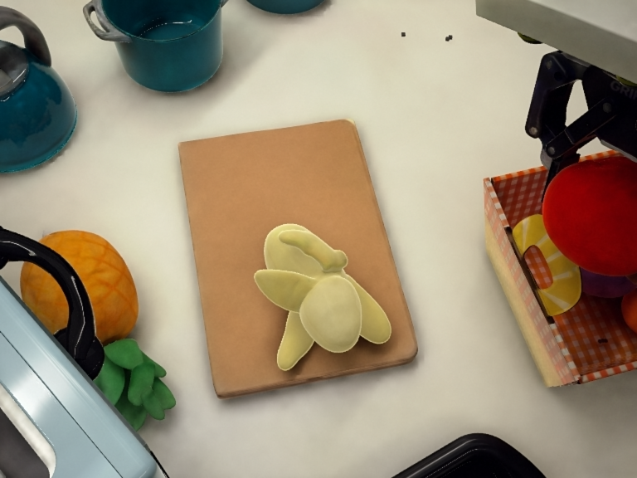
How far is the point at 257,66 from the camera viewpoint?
0.755 metres

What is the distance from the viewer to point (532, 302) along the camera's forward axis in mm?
554

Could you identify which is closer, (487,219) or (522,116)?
(487,219)

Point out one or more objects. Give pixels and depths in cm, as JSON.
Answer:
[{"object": "banana plush toy", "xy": [318, 310], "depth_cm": 55.0}, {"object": "teal kettle", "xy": [40, 133], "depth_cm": 66.0}]

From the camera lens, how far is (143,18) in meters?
0.762

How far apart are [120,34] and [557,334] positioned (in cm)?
46.2

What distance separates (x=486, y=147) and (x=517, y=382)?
243mm

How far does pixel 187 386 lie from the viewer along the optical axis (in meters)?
0.592

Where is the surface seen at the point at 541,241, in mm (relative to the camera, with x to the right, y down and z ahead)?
(168, 2, 539)

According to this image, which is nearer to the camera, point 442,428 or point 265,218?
point 442,428

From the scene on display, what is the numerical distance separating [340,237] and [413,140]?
0.475 ft

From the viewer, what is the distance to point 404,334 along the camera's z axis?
60.6cm

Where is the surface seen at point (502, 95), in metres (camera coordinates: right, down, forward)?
(0.194, -0.152, 0.755)

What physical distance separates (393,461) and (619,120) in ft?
1.023

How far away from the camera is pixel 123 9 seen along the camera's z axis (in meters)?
0.730

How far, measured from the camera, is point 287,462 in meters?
0.567

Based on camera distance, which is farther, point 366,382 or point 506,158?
point 506,158

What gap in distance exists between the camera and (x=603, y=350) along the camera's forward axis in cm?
61.8
